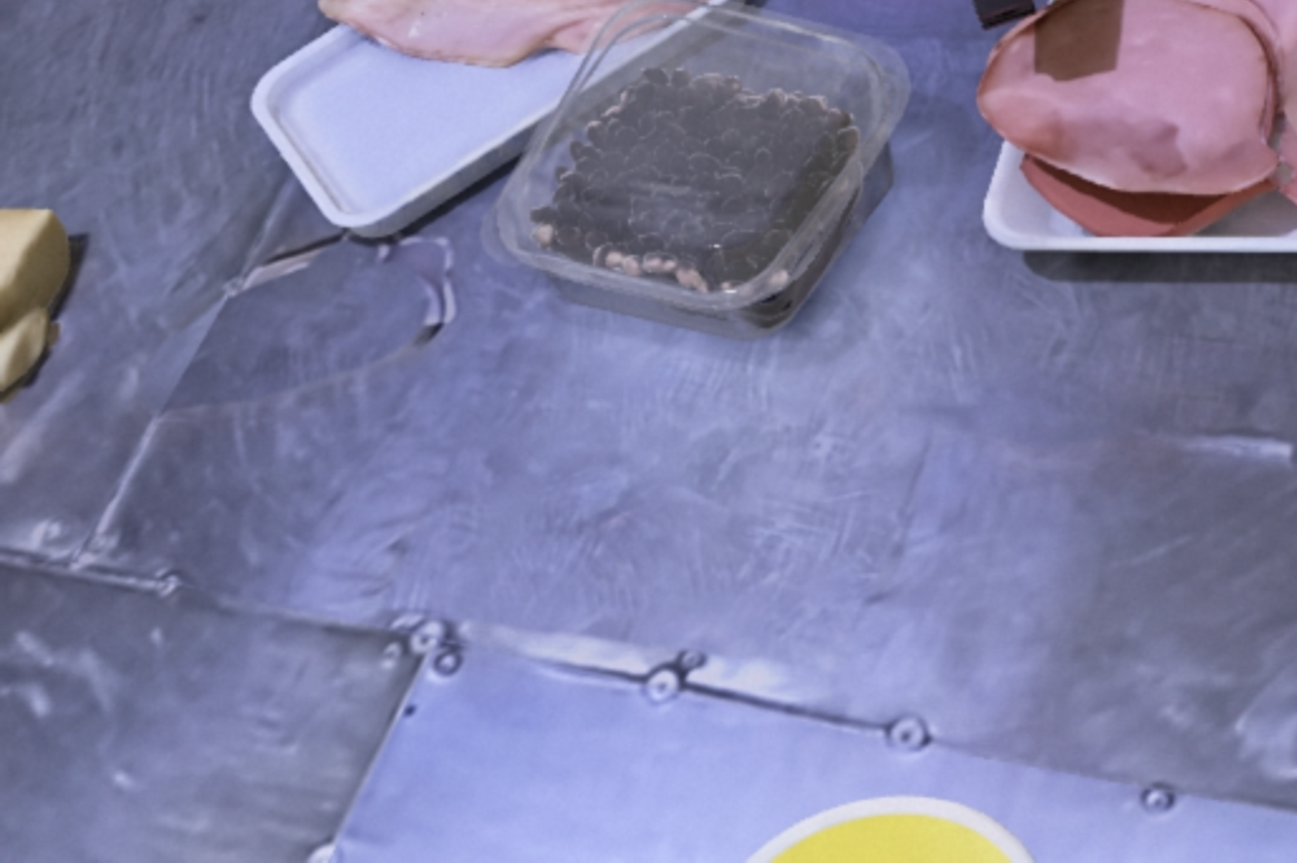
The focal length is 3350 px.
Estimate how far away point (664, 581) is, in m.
1.272
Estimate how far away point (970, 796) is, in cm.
117.2
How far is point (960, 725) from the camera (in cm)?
119.2
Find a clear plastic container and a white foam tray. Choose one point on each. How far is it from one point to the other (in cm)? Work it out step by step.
Clear plastic container: at (609, 193), depth ≈ 131.8 cm
White foam tray: at (415, 150), depth ≈ 145.6 cm
Gap in the image plane ≈ 9.5 cm
Depth gap = 145.6 - 131.8 = 13.8 cm
Total distance = √(gap in the image plane² + depth gap²) = √(9.5² + 13.8²) = 16.8 cm
